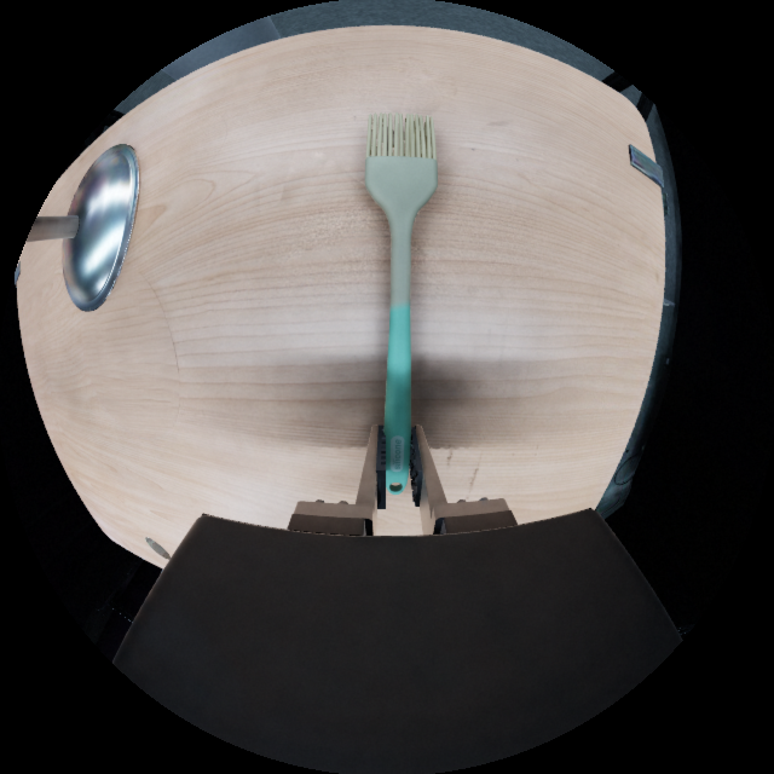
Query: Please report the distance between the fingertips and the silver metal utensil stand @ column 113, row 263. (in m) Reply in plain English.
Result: Around 0.242 metres, I'd say.
